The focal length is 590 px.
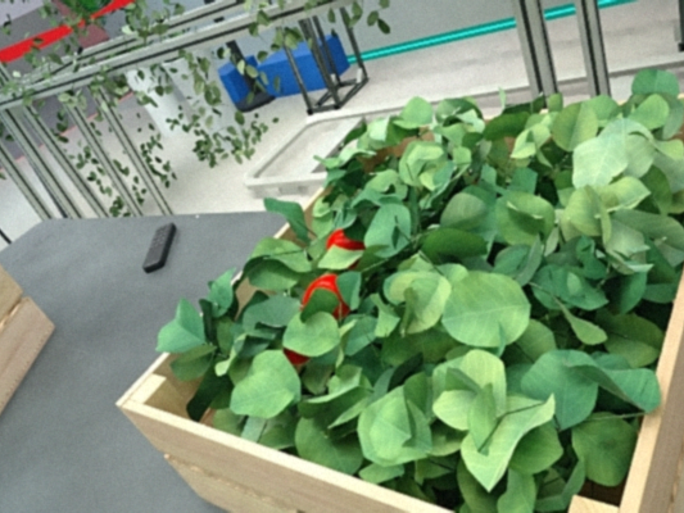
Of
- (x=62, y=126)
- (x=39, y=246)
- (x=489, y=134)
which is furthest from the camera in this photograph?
(x=62, y=126)

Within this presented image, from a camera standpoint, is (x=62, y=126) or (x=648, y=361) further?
(x=62, y=126)

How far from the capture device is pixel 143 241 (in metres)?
1.11

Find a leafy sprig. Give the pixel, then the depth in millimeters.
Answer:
(487,407), 283 millimeters

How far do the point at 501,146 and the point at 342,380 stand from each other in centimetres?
30.6

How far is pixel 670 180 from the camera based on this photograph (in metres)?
0.46

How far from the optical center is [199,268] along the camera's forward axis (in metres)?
0.93

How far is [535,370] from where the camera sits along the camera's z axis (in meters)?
0.32

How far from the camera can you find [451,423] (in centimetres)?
29.3

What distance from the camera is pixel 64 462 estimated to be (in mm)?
676

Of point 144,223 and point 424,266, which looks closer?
point 424,266

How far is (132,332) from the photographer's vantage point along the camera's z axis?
0.85m

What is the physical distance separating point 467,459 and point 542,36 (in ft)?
2.24

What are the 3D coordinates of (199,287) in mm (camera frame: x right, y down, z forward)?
(-210, 46, 880)

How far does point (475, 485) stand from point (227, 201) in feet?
7.16

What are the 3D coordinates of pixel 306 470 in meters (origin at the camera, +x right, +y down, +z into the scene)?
(-0.021, 0.124, 0.345)

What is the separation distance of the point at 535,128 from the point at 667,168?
108 millimetres

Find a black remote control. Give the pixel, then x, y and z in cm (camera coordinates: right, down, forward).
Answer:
(161, 248), at (-30.7, -1.4, 101.4)

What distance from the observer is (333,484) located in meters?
0.33
